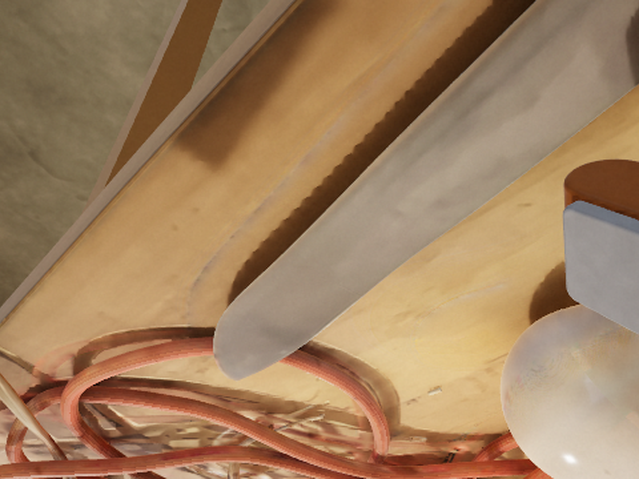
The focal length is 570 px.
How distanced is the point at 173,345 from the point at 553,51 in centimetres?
16.4

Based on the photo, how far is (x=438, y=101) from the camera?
12.8cm

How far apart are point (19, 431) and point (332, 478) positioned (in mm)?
146

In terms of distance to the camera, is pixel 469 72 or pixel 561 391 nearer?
pixel 469 72

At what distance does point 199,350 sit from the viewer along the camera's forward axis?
0.706 feet

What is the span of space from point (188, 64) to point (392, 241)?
50.1cm

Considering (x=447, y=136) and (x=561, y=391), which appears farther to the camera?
(x=561, y=391)

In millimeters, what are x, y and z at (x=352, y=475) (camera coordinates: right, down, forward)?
(15, 111, 267)

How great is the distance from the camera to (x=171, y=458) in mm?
256

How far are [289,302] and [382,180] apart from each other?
0.059m

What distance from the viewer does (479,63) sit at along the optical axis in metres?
0.121

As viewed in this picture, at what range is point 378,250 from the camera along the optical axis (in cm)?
16.4

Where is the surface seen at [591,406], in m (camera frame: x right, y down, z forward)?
(0.075, 0.046, 0.158)

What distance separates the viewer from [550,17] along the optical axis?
113mm

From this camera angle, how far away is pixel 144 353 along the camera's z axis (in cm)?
21.7

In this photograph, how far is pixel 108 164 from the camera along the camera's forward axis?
1.580 ft
